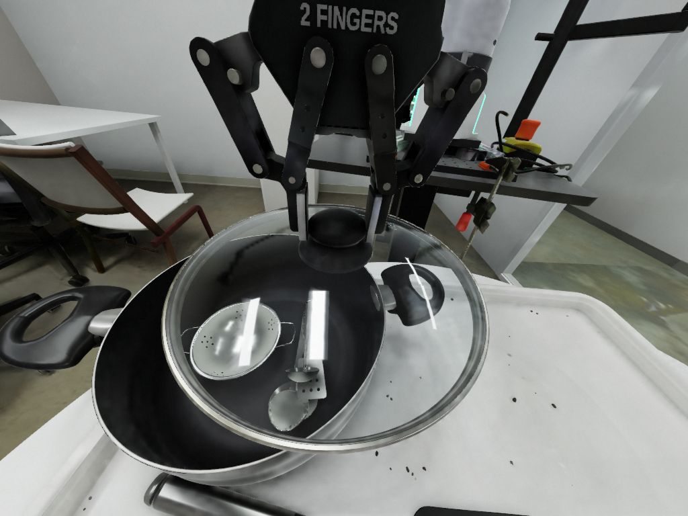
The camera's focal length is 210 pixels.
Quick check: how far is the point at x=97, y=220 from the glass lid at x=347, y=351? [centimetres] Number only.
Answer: 166.8
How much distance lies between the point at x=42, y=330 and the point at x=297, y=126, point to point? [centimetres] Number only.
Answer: 167.4
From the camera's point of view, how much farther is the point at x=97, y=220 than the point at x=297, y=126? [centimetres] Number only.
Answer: 101.6
